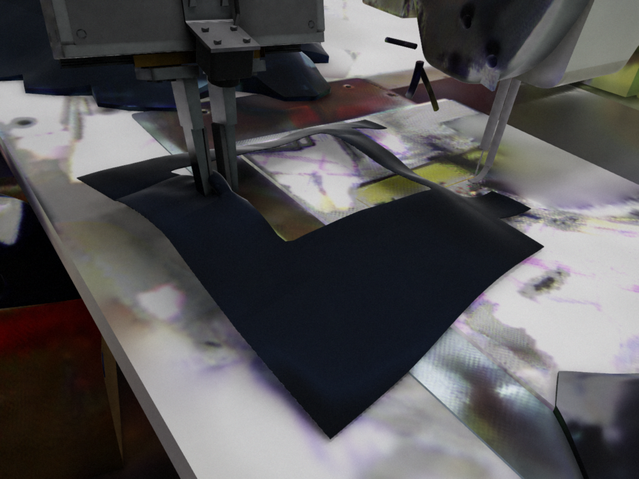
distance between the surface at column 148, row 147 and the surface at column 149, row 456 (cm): 103
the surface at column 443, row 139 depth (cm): 57
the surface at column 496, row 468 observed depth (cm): 25
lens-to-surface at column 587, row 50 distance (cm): 35
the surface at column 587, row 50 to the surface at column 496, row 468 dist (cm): 28
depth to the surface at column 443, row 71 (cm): 39
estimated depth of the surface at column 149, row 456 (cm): 126
